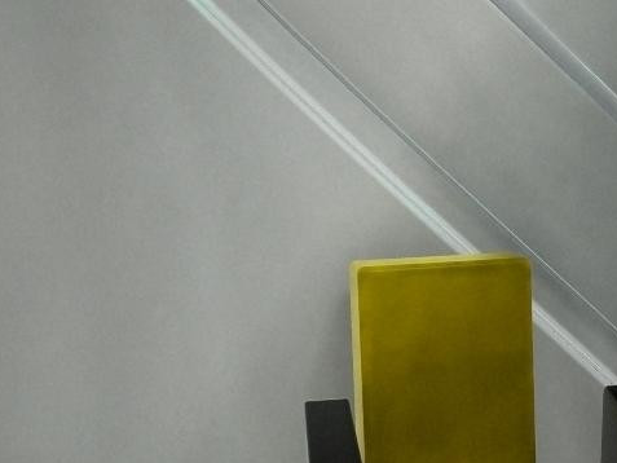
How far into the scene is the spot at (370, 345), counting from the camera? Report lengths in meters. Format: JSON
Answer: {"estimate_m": 0.167}
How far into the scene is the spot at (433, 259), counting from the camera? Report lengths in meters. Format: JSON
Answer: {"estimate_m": 0.174}
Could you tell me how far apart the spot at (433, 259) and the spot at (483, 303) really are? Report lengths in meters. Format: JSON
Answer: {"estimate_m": 0.012}
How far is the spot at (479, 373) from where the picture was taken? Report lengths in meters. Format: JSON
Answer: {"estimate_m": 0.169}
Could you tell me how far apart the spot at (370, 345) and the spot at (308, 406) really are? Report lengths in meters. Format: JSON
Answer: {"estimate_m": 0.016}
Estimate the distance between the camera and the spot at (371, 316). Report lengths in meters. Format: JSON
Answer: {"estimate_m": 0.167}
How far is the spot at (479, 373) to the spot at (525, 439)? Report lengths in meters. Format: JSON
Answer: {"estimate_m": 0.014}
